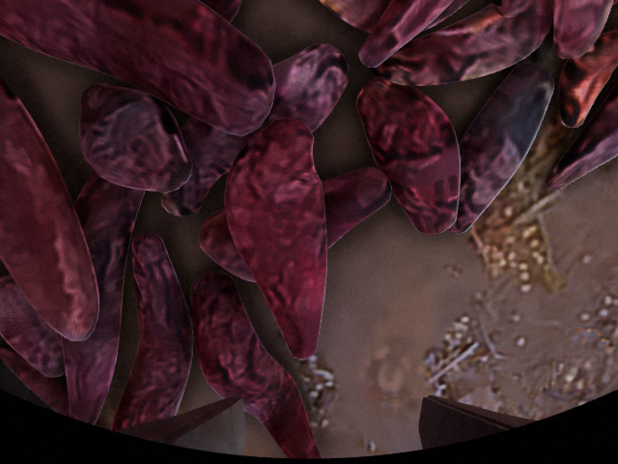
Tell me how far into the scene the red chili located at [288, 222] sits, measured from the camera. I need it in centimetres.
18.1 cm

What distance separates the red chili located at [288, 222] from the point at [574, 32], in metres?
0.112 m

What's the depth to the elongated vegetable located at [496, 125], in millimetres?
188 mm

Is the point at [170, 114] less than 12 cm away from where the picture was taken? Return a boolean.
False

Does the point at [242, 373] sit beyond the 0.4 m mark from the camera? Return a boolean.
False

